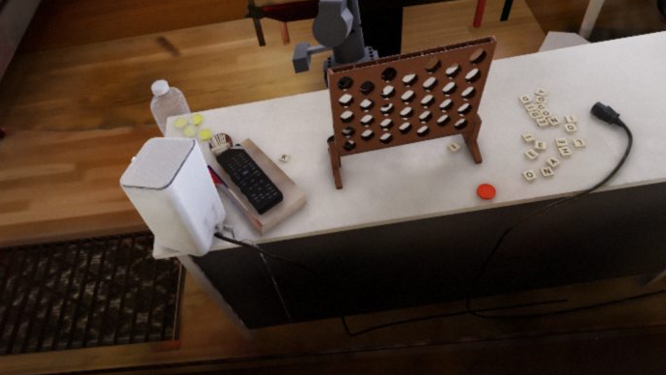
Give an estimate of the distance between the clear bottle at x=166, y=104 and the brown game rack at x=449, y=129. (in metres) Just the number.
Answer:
0.511
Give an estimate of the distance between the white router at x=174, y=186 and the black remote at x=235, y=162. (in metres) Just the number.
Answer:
0.219
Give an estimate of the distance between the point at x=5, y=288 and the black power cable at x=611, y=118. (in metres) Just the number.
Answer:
1.882
